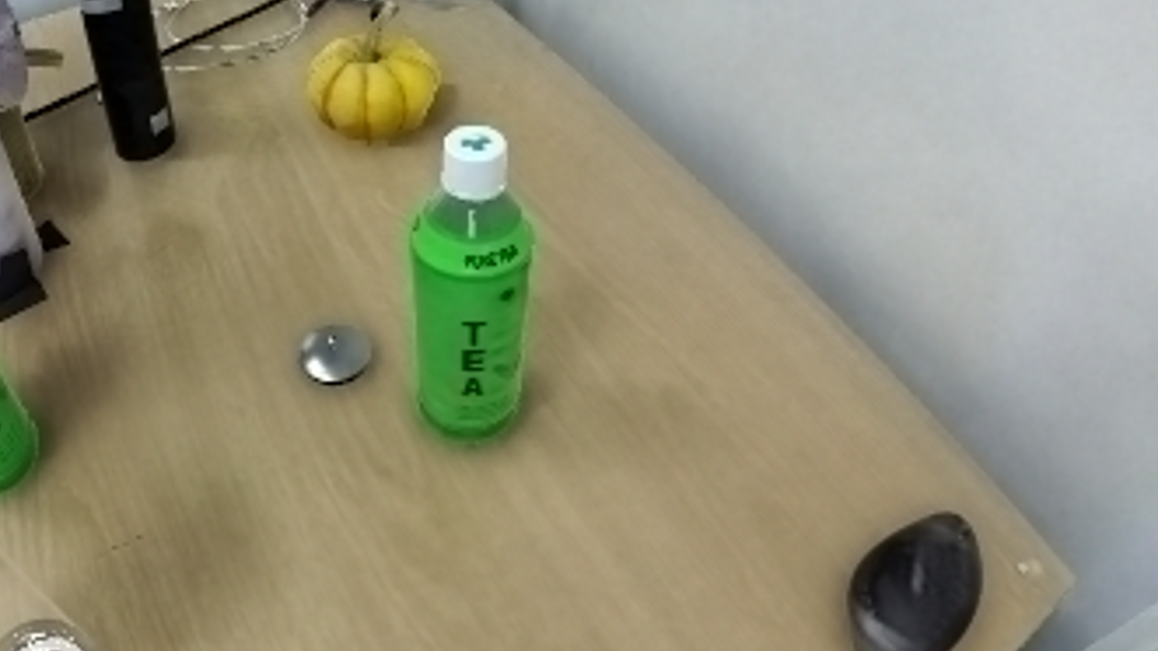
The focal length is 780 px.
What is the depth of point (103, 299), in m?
0.54
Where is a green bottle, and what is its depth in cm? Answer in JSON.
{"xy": [474, 313], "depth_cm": 40.3}
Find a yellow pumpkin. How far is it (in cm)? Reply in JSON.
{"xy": [341, 89], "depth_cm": 65.9}
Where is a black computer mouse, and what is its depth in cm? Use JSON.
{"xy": [928, 582], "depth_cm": 39.8}
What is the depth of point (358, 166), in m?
0.68
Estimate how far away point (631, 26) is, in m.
0.85
